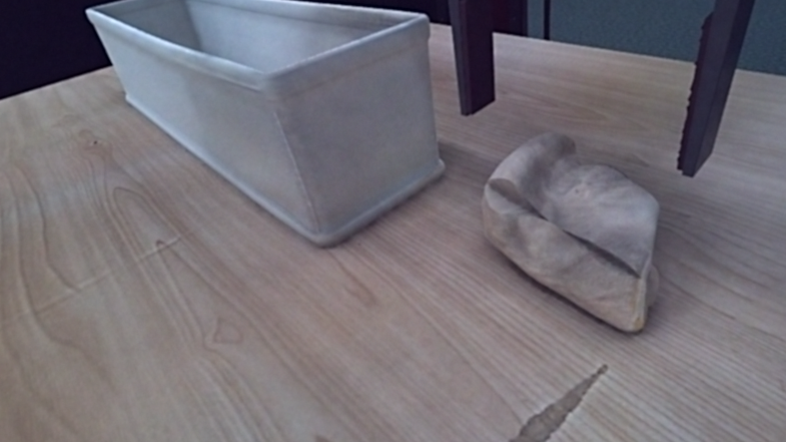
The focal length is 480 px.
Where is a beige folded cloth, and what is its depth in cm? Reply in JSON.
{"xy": [573, 239], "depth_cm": 20.2}
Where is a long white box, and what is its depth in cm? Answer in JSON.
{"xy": [236, 68], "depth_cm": 23.2}
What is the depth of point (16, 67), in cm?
140.2
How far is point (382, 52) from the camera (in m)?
0.249
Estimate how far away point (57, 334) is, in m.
0.238
